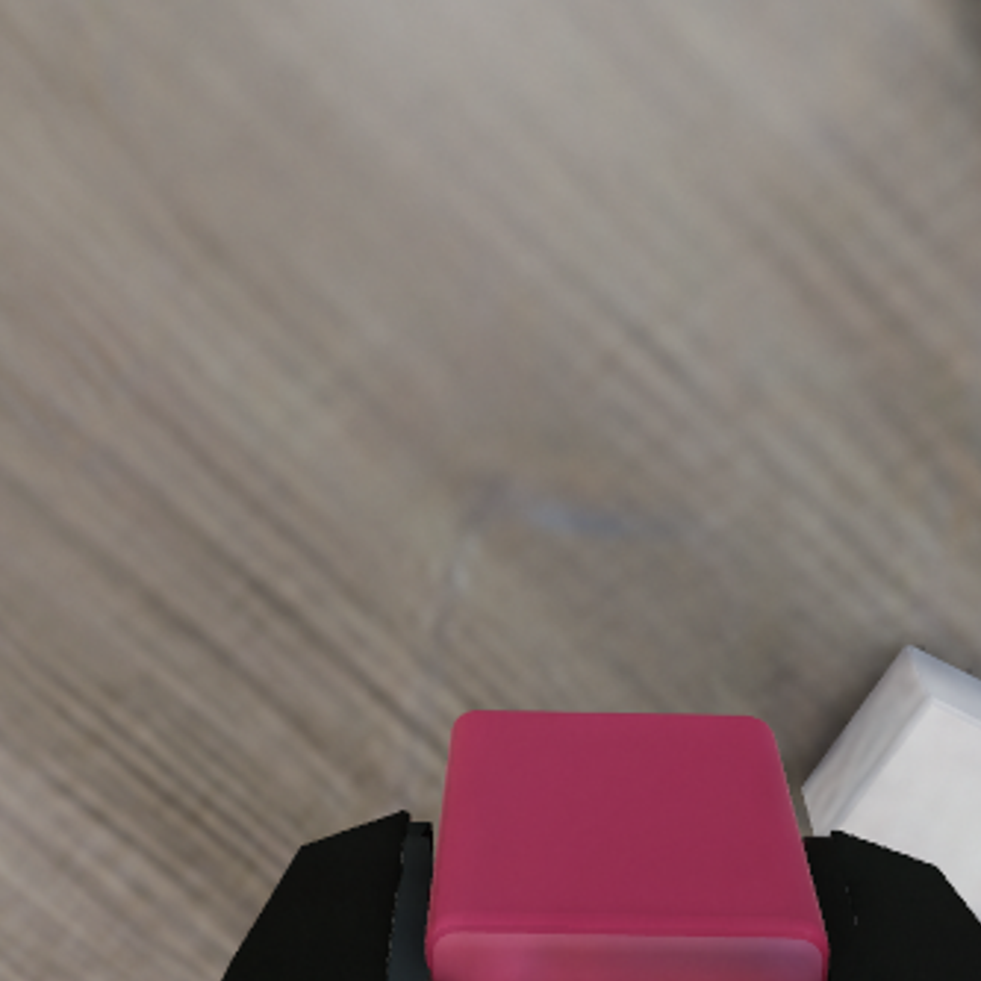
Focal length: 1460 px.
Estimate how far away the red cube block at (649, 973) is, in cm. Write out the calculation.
Physical size ≈ 2.8 cm
Edges: (430, 970), (827, 977)
Size in the image = √((827 - 430)² + (977 - 970)²) = 397 px
Depth = focal length × physical size / size in the image = 1460 × 2.8 / 397 = 10.3 cm
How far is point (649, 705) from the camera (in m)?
0.22
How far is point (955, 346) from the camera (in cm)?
19.8
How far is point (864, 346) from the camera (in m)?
0.20
